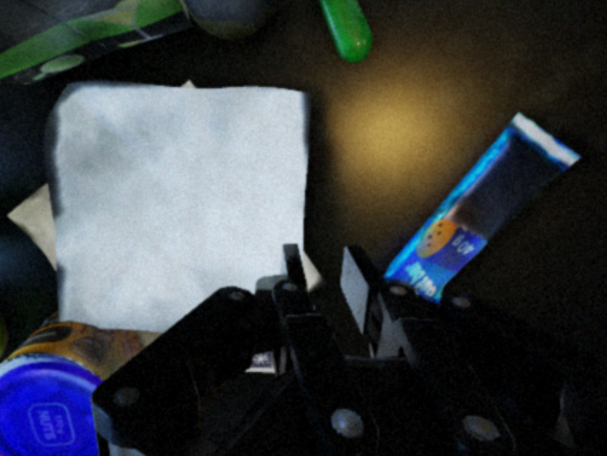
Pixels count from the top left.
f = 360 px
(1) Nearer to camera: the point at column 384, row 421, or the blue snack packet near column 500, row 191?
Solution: point at column 384, row 421
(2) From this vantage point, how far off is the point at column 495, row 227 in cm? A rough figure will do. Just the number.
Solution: 26
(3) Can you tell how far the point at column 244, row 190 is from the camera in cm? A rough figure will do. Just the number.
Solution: 24
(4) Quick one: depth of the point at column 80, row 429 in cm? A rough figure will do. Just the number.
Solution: 21
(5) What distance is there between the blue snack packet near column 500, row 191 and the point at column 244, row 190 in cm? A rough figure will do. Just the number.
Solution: 17
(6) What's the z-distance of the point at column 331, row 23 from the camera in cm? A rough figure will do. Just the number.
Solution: 22
